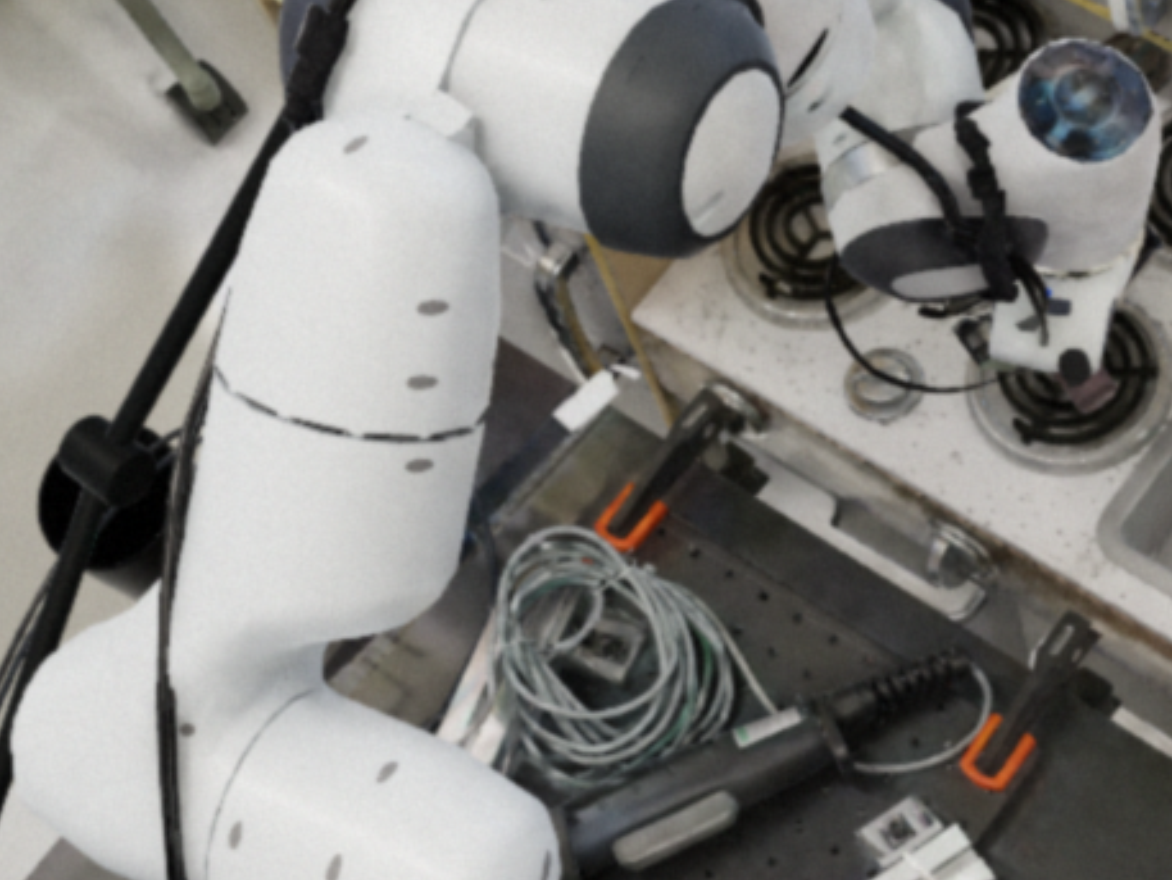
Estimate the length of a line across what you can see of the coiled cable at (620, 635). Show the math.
Physical span: about 11.9 cm
Opposite edges: (505, 684), (694, 605)
Span in the image = sqrt((694 - 505)^2 + (684 - 605)^2) = 205 px
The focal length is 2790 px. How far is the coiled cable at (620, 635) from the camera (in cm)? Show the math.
Depth = focal length * physical span / span in the image = 2790 * 11.9 / 205 = 162.0 cm
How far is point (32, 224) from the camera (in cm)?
270.9
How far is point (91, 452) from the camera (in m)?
1.55
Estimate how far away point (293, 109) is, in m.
1.11
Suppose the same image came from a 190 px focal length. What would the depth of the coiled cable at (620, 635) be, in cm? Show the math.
Depth = focal length * physical span / span in the image = 190 * 11.9 / 205 = 11.0 cm
